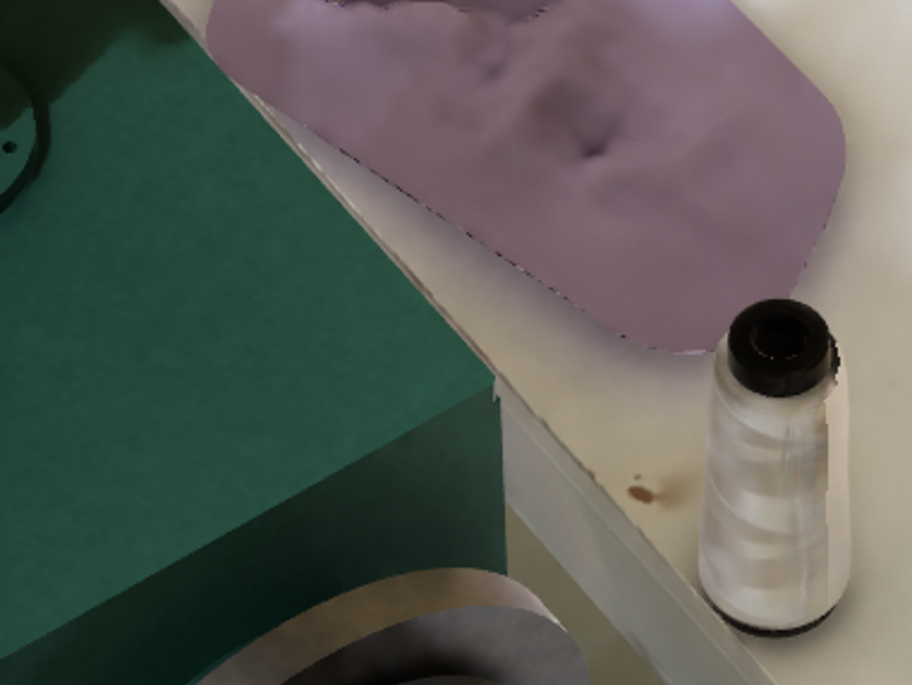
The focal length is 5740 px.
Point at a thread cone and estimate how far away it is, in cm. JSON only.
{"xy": [767, 379], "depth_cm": 188.3}
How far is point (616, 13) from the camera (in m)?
2.150
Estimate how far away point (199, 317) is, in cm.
151.8
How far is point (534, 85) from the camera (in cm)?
211.4
